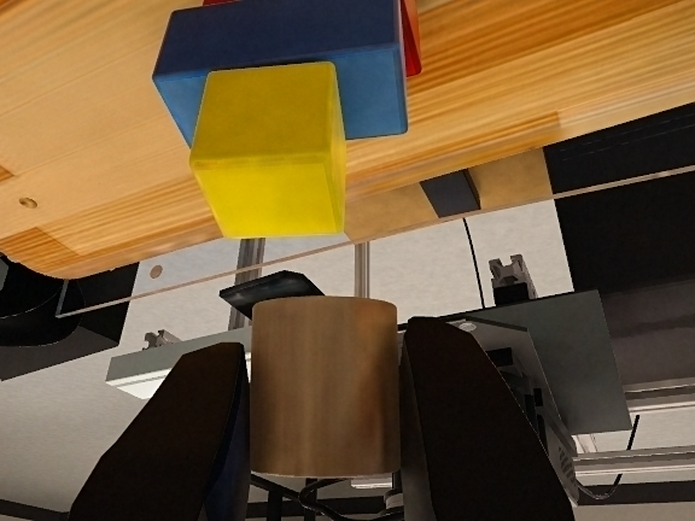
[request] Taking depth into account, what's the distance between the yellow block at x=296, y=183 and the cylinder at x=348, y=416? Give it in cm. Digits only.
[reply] 5.1
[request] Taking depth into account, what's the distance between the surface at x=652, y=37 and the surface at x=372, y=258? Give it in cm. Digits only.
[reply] 111.4
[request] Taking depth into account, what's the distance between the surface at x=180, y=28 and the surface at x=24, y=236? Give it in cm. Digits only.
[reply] 20.5
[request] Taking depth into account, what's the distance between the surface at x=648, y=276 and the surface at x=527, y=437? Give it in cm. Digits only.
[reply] 43.7
